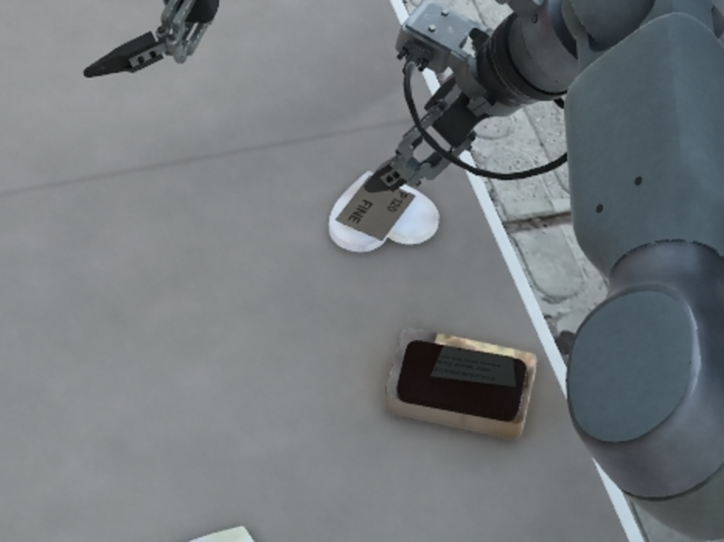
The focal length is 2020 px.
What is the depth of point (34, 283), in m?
1.600
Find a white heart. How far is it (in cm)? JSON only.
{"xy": [409, 227], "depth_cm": 163.0}
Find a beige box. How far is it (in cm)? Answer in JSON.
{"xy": [403, 410], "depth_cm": 150.7}
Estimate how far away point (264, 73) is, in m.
1.763
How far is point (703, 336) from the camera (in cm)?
107.0
